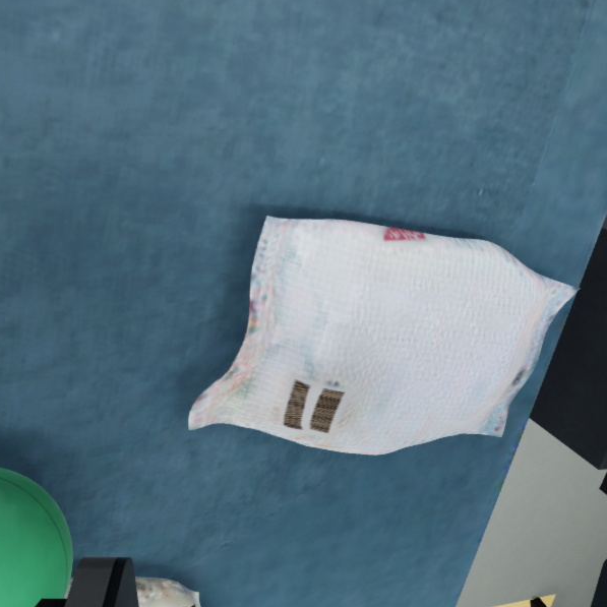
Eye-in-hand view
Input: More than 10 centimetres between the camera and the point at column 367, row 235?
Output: yep
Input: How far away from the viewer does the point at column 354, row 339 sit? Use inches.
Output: Measured from the camera, the point at column 354, row 339 is 10.8 inches away.
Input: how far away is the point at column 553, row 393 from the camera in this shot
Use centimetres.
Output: Along the camera's viewing axis, the point at column 553, row 393 is 49.7 centimetres out.
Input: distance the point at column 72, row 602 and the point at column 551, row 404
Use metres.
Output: Taking depth into account, the point at column 72, row 602 and the point at column 551, row 404 are 0.449 metres apart.
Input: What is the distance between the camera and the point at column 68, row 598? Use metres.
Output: The point at column 68, row 598 appears at a camera distance of 0.097 metres.
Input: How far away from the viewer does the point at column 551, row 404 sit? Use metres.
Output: The z-distance from the camera to the point at column 551, row 404 is 0.498 metres.
